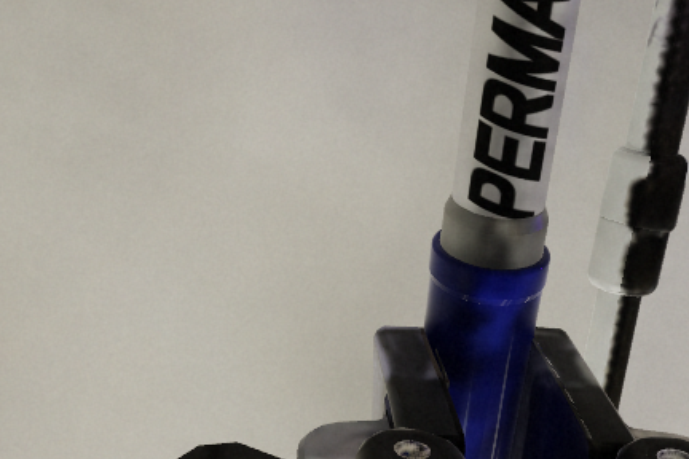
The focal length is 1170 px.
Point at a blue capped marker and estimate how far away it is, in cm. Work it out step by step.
Pixel: (480, 207)
Edge pixels: (470, 55), (569, 71)
Size in pixels = √((569 - 470)² + (71 - 55)²) = 100 px
Real size ≈ 1.2 cm
Depth = focal length × real size / size in pixels = 1170 × 1.2 / 100 = 14.0 cm
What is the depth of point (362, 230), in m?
0.667
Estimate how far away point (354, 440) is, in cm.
13.8
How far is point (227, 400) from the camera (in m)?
0.663
